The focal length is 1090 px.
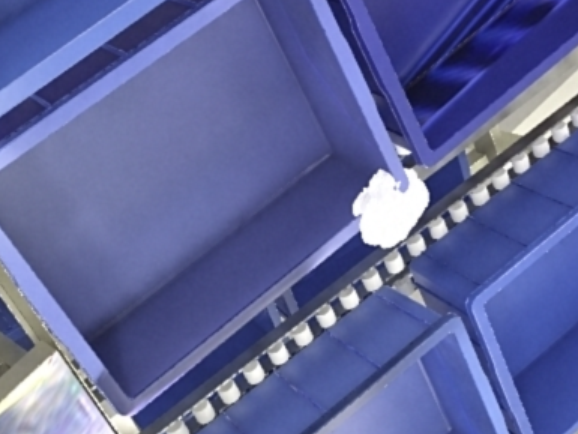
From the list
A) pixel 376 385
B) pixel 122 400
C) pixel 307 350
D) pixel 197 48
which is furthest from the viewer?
pixel 307 350

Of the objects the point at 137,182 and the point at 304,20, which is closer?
the point at 304,20

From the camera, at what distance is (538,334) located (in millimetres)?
1886

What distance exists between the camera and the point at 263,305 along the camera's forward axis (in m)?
1.352

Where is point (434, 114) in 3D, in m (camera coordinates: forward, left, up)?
(1.488, -0.199, 0.140)

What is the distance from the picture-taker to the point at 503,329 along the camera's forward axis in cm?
183.7

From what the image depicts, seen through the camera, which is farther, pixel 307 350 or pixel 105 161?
pixel 307 350

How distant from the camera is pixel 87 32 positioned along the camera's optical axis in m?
0.949

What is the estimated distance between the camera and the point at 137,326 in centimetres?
141.6

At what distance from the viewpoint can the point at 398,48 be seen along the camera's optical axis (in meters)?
1.541

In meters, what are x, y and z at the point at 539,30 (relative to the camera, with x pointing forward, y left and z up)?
(1.535, -0.356, 0.264)

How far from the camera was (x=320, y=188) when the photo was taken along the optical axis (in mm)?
1481

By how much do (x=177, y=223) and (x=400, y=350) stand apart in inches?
14.30

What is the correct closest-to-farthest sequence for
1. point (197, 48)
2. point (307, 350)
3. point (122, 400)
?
point (122, 400) → point (197, 48) → point (307, 350)

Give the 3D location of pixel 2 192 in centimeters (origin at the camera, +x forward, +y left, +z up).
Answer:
(130.8, 34.0, 2.9)

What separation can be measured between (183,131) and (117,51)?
229mm

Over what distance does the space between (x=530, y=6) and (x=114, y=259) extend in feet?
2.335

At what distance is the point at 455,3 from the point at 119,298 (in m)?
0.635

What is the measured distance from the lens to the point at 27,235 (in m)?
1.342

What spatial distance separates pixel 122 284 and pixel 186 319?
0.111 meters

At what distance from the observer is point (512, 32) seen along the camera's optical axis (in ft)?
5.138

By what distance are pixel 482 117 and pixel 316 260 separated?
0.983 ft
